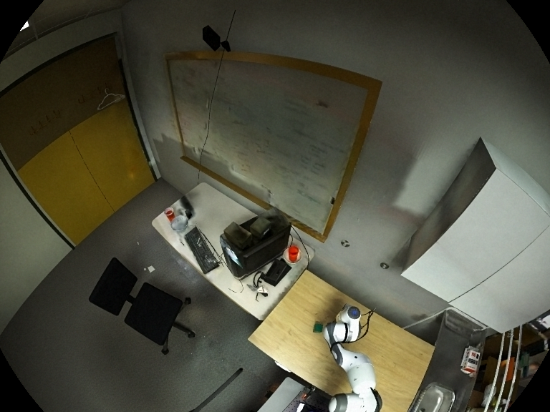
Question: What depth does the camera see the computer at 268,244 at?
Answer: Approx. 1.427 m.

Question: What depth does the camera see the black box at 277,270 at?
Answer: Approx. 1.609 m.

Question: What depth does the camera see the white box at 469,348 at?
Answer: Approx. 0.915 m.

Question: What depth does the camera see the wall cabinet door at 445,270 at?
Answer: Approx. 0.764 m.

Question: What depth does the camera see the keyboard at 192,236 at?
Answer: Approx. 1.800 m.

